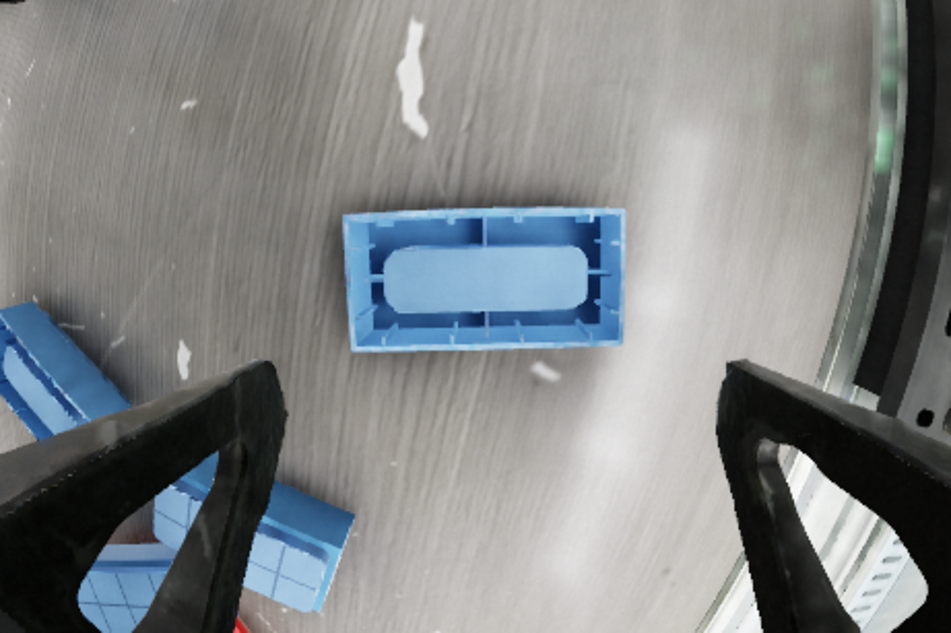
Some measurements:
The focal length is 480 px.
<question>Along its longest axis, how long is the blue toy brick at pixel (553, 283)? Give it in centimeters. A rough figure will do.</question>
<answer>I'd say 7 centimetres.</answer>
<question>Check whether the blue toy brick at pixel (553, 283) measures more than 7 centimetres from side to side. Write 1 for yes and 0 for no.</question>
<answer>0</answer>
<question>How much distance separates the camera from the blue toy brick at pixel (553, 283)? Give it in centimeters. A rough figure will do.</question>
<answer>11 centimetres.</answer>
